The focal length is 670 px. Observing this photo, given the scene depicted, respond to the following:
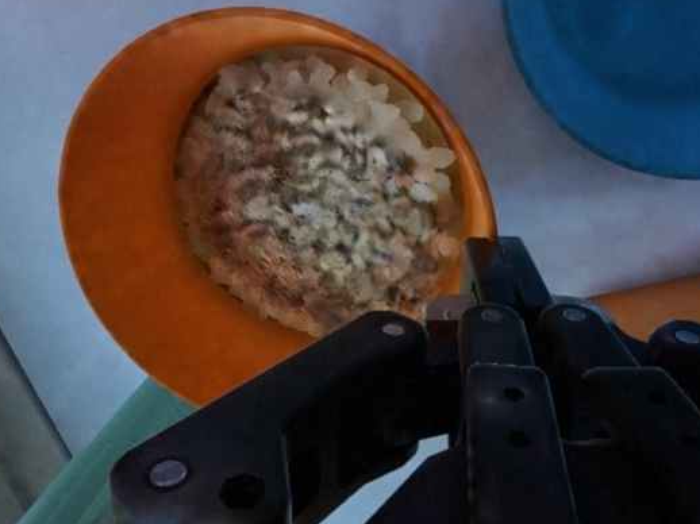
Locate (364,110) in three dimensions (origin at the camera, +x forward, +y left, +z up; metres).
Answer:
(0.184, -0.004, 0.042)

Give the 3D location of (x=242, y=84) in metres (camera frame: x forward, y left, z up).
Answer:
(0.196, 0.031, 0.052)

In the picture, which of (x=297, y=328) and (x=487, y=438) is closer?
(x=487, y=438)

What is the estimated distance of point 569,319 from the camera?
0.391ft

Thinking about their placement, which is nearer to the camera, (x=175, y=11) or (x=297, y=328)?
(x=297, y=328)

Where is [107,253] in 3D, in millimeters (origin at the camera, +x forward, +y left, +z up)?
(198, 71, 3)

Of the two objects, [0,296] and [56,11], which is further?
[0,296]

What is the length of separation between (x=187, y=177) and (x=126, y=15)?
94mm

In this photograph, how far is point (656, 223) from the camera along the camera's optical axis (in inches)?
9.97

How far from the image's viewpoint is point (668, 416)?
8.9 centimetres

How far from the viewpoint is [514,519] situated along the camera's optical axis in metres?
0.073

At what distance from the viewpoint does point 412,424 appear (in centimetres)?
11.9

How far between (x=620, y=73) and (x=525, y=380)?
173 millimetres

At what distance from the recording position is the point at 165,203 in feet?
0.715

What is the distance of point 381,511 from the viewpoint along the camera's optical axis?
3.33 inches

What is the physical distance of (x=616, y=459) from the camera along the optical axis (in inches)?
3.59

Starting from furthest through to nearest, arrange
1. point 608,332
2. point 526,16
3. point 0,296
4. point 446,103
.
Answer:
1. point 0,296
2. point 446,103
3. point 526,16
4. point 608,332

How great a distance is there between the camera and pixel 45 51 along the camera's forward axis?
279 mm

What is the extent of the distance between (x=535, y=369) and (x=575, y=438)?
0.016 meters

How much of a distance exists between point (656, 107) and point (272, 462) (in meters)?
0.199

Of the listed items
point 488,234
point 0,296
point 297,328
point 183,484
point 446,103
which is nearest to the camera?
point 183,484

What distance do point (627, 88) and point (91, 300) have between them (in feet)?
0.623

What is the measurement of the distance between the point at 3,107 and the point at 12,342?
0.130 m
